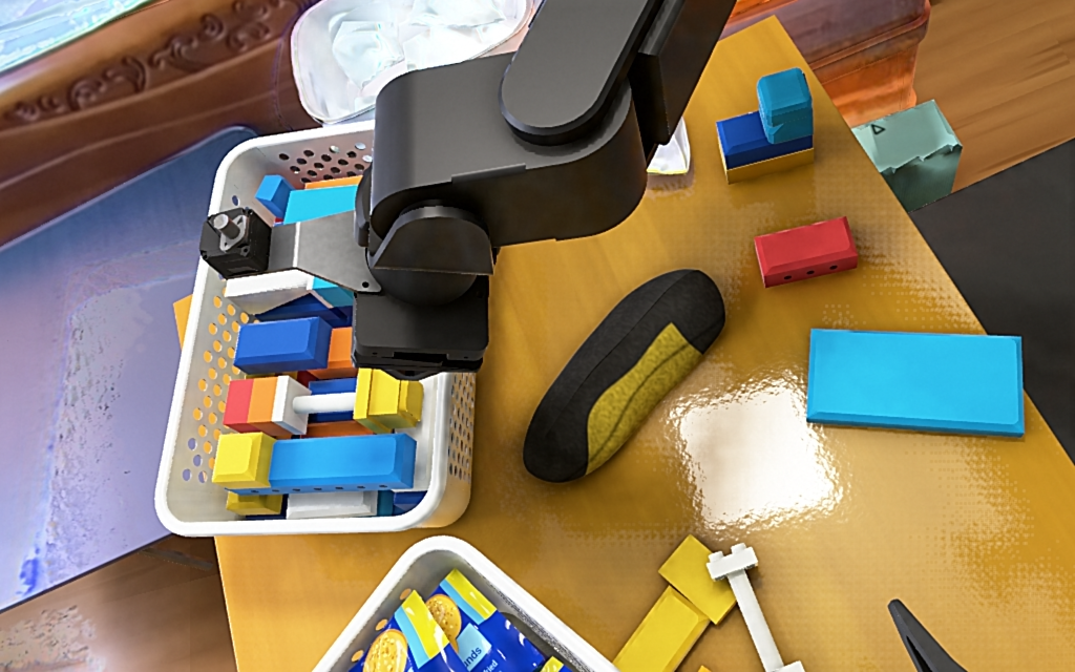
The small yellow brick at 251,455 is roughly 3.5 cm across.
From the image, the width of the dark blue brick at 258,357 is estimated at 3.8 cm.
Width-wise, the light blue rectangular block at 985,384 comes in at 6.5 cm.
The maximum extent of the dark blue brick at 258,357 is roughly 6.7 cm.
